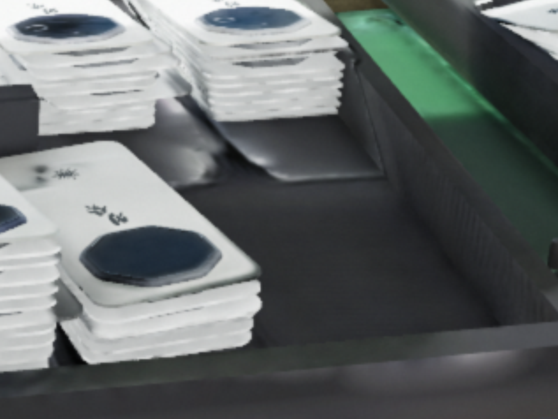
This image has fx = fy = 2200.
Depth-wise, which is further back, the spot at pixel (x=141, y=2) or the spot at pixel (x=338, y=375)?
From the camera's viewpoint, the farther of the spot at pixel (x=141, y=2) and the spot at pixel (x=338, y=375) is the spot at pixel (x=141, y=2).
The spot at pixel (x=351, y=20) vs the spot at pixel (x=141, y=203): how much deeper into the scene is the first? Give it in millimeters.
The depth gap between the spot at pixel (x=141, y=203) and the farther spot at pixel (x=351, y=20) is 298 mm.
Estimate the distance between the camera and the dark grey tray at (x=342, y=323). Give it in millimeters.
The camera is separated from the dark grey tray at (x=342, y=323) by 943 mm.
